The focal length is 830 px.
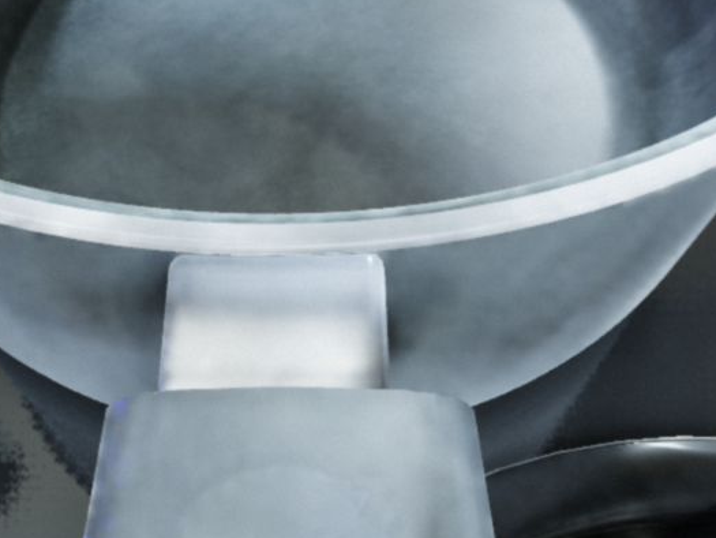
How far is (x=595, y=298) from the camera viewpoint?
0.120 meters

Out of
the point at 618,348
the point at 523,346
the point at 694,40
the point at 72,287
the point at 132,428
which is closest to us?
the point at 132,428

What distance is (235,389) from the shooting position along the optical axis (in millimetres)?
76

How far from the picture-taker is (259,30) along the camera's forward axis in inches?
8.13

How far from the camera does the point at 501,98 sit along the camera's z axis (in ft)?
0.651

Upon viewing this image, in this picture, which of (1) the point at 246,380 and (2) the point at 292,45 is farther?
(2) the point at 292,45

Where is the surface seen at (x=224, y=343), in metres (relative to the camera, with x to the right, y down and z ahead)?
(-0.013, 0.007, 0.080)

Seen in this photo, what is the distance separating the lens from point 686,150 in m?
0.083

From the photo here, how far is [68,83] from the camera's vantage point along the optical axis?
19.6 cm

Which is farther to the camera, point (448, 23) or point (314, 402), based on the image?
point (448, 23)

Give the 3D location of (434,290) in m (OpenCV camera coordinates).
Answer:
(0.009, 0.002, 0.096)

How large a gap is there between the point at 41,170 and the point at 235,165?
0.143ft

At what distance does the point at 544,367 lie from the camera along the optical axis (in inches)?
5.58

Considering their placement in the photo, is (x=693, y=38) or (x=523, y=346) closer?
(x=523, y=346)

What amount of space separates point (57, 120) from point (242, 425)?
13.9 cm

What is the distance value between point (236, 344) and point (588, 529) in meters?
0.097

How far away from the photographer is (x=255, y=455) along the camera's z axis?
7.2 centimetres

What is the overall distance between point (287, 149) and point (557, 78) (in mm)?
66

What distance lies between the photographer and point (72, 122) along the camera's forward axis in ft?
0.623

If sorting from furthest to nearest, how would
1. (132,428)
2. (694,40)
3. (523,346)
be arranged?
(694,40), (523,346), (132,428)

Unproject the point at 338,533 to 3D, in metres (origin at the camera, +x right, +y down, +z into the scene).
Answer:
(-0.002, 0.022, 0.068)

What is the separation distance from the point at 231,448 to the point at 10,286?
4.8 cm

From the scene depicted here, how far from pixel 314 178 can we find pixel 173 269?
0.337ft
